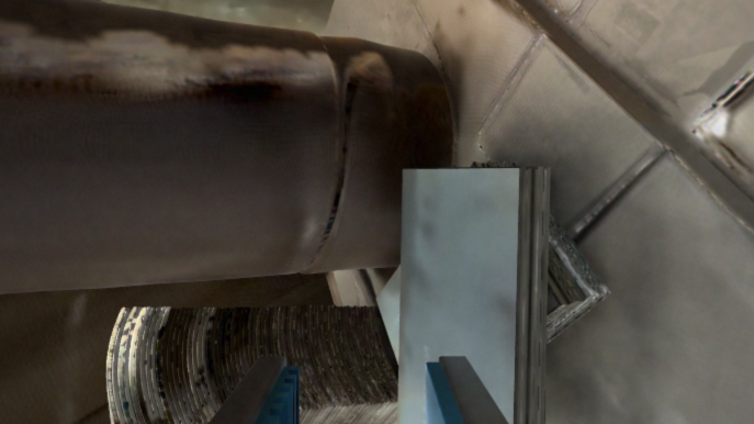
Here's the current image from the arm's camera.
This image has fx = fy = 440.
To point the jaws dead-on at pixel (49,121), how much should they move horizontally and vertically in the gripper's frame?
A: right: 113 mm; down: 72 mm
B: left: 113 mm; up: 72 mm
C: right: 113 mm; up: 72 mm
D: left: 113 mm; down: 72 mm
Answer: B
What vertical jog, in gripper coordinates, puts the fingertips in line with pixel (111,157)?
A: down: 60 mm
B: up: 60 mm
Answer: B
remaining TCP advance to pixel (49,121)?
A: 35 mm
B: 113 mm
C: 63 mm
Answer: C
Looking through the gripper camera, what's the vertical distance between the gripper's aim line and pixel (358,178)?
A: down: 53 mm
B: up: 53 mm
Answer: B
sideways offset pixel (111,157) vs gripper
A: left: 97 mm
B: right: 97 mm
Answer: A
